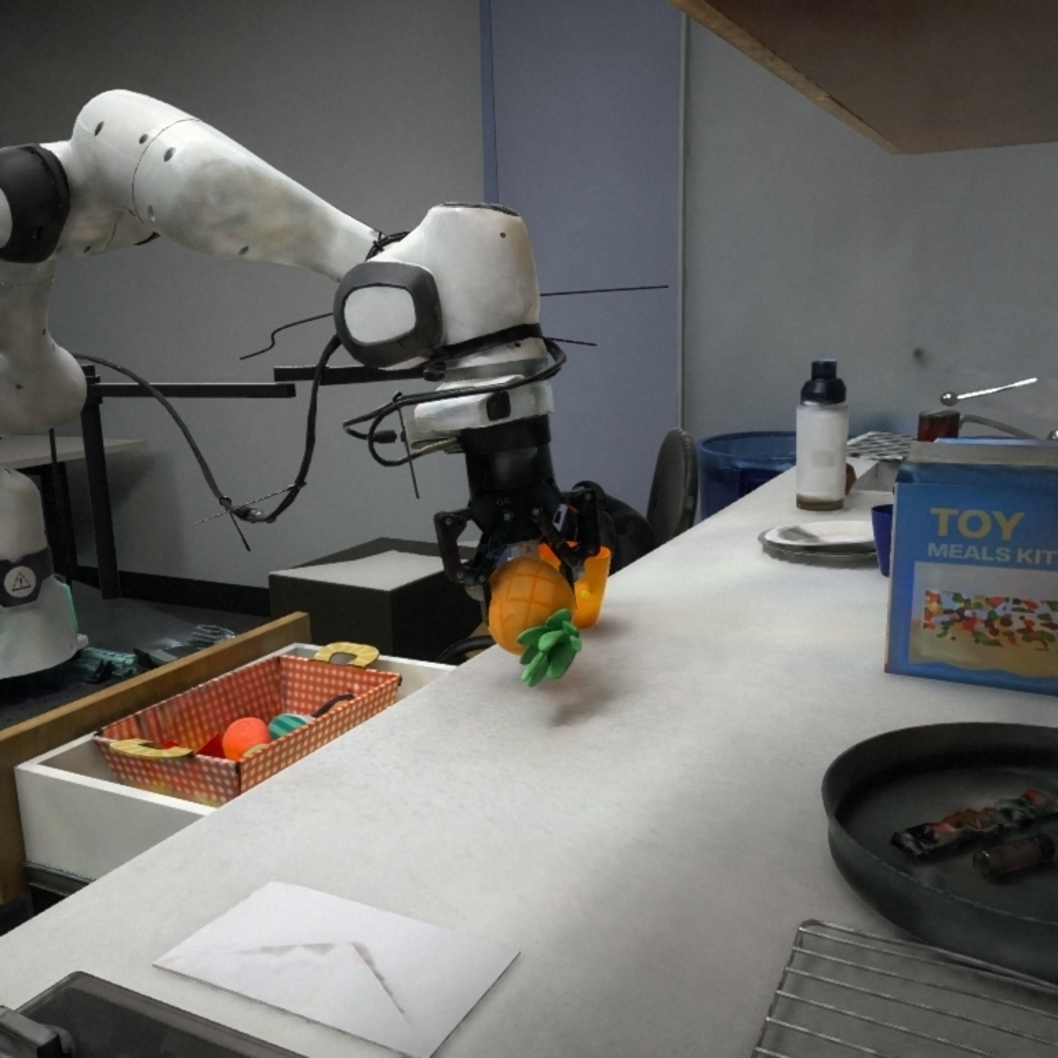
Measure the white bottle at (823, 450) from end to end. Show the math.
Physical size ≈ 23.3 cm
Opposite edges: (823, 359), (823, 511)
Size in the image = 511 - 359 = 152 px
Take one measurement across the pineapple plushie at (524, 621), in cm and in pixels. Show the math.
Physical size ≈ 7.8 cm
Opposite edges: (496, 641), (571, 590)
Size in the image = sqrt((571 - 496)^2 + (641 - 590)^2) = 91 px
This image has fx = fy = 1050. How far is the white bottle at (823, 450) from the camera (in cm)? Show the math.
Depth = focal length * physical size / size in the image = 1050 * 23.3 / 152 = 161.0 cm
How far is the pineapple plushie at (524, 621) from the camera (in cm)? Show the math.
Depth = focal length * physical size / size in the image = 1050 * 7.8 / 91 = 90.0 cm
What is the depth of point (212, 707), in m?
1.13
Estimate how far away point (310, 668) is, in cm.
120.6
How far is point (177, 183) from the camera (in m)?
0.92
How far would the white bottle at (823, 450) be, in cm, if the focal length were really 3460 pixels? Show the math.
Depth = focal length * physical size / size in the image = 3460 * 23.3 / 152 = 530.4 cm
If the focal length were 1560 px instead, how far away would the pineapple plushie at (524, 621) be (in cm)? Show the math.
Depth = focal length * physical size / size in the image = 1560 * 7.8 / 91 = 133.7 cm
